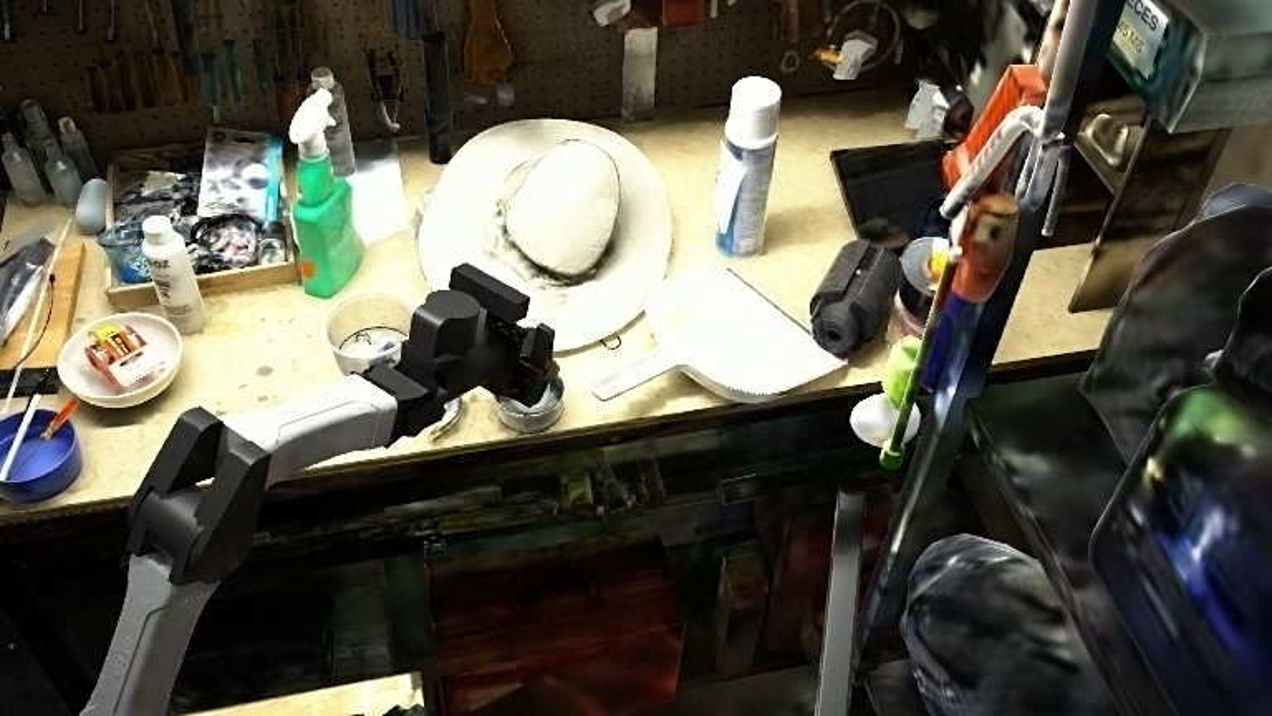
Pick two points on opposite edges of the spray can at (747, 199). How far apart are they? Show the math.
Real size ≈ 7.4 cm
Opposite edges: (713, 194), (768, 202)
Size in pixels = sqrt((768 - 713)^2 + (202 - 194)^2) = 56 px
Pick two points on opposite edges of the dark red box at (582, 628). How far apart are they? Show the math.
Real size ≈ 37.9 cm
Opposite edges: (433, 647), (685, 616)
Size in pixels = sqrt((685 - 433)^2 + (647 - 616)^2) = 254 px
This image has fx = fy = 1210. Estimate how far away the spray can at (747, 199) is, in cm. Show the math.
Distance from the camera = focal length * real size / size in pixels = 1210 * 7.4 / 56 = 159.9 cm
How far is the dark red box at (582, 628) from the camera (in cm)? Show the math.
Distance from the camera = focal length * real size / size in pixels = 1210 * 37.9 / 254 = 180.5 cm
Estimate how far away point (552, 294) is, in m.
1.58
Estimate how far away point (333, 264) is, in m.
1.59
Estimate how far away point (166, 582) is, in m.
1.04
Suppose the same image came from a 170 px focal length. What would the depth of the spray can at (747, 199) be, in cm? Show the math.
Distance from the camera = focal length * real size / size in pixels = 170 * 7.4 / 56 = 22.5 cm
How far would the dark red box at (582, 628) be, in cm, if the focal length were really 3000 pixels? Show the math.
Distance from the camera = focal length * real size / size in pixels = 3000 * 37.9 / 254 = 447.6 cm
